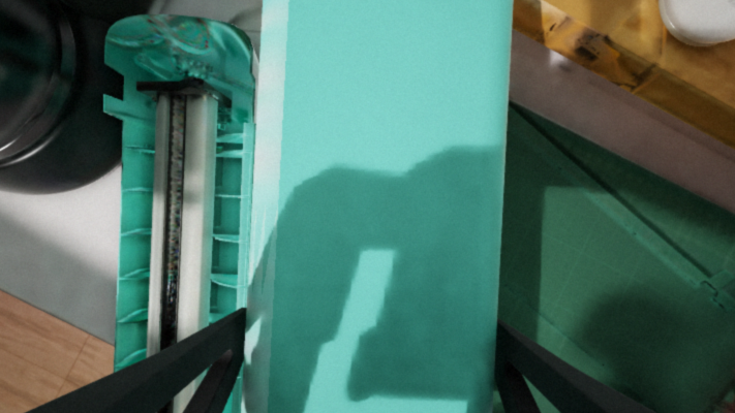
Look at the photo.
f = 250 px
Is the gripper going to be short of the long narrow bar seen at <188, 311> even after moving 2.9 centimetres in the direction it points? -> Yes
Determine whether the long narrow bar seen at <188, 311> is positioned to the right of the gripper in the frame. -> No
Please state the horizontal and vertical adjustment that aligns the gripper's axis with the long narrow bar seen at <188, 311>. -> 13.3 centimetres left, then 5.2 centimetres down
